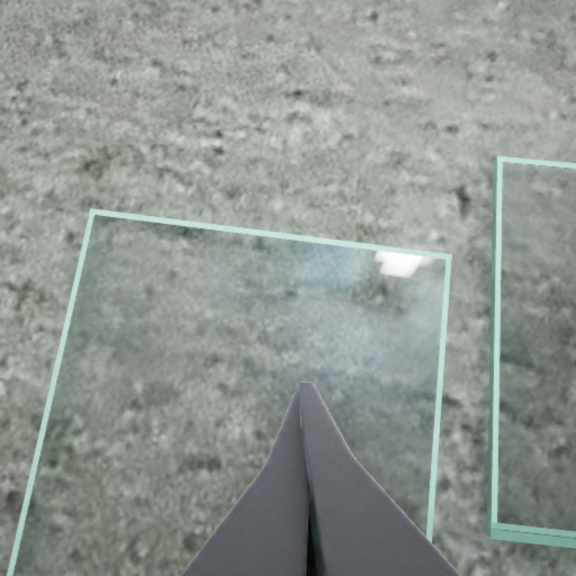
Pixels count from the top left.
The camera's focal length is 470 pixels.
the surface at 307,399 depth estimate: 3.9 inches.
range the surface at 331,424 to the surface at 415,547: 1.3 inches.
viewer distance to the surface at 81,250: 5.1 inches.
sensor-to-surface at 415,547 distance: 2.2 inches.
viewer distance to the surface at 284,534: 2.5 inches.
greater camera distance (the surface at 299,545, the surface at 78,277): The surface at 78,277.
